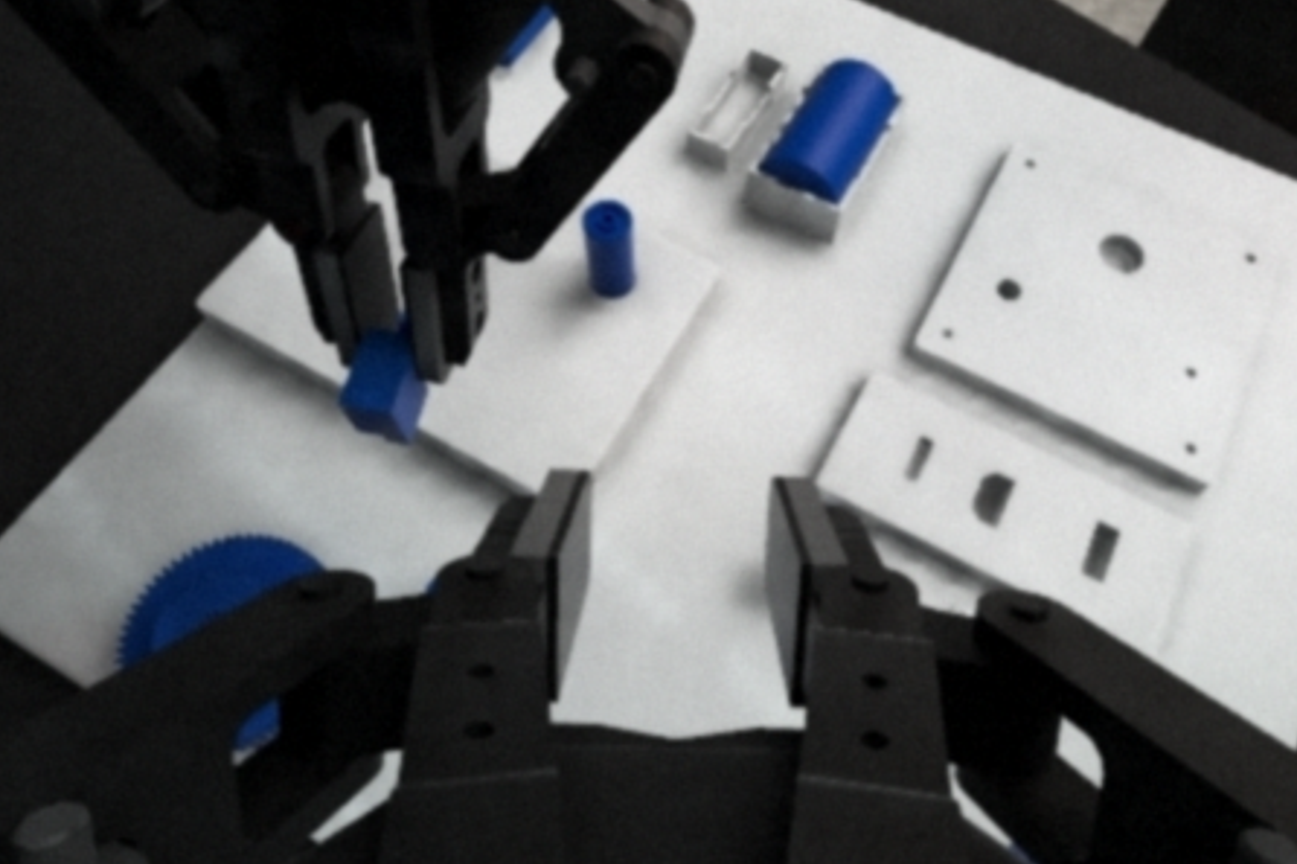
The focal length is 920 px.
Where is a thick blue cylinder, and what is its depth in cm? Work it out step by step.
Location: (818, 126)
Edge pixels: (799, 107), (872, 153)
Size in pixels = √((872 − 799)² + (153 − 107)²) = 86 px
True size ≈ 3.3 cm
Distance = focal length × true size ÷ size in pixels = 920 × 3.3 ÷ 86 = 35.3 cm
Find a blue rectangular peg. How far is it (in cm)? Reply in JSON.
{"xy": [391, 382], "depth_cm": 21.5}
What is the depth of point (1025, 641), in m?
0.105
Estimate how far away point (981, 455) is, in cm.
31.1
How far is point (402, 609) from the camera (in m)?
0.116
